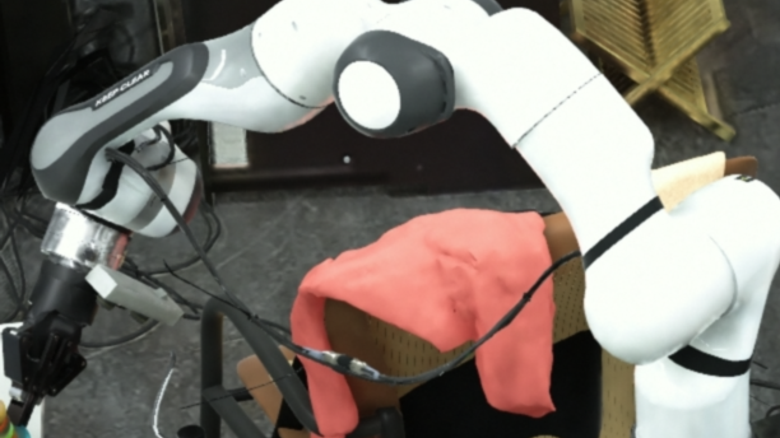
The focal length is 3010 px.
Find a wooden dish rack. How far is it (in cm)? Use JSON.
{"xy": [583, 36], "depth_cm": 499.1}
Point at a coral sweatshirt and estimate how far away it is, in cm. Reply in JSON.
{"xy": [473, 288], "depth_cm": 319.2}
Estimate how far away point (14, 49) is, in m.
5.030
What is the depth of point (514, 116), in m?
2.811
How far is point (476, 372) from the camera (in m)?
3.484
